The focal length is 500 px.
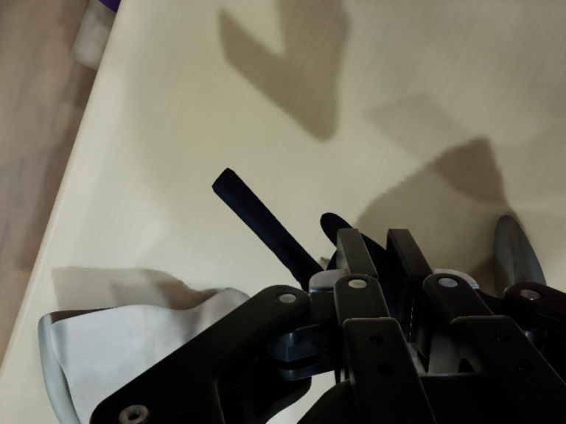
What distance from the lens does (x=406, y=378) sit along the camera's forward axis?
0.09m

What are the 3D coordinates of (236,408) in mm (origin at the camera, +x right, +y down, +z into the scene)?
(-10, 43, 109)

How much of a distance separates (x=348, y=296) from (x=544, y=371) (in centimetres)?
4.5

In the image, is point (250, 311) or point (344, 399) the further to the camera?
point (250, 311)

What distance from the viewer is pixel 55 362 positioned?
1.226ft

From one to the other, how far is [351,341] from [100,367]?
339 millimetres

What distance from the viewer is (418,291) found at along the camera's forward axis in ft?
0.45

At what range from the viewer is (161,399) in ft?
0.29

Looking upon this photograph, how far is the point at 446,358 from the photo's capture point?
0.11m

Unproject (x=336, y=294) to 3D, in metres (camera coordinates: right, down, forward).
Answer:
(0.013, 0.021, 0.124)

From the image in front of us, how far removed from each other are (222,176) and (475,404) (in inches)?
7.90

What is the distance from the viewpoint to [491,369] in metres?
0.09

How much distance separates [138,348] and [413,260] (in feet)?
0.99

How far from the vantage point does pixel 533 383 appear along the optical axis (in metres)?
0.09

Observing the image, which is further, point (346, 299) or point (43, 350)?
point (43, 350)

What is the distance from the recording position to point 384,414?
0.08 m

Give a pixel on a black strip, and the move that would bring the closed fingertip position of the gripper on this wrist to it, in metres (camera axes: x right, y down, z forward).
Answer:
[267,224], offset (-0.039, -0.009, 0.092)

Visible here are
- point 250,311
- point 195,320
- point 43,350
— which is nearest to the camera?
point 250,311
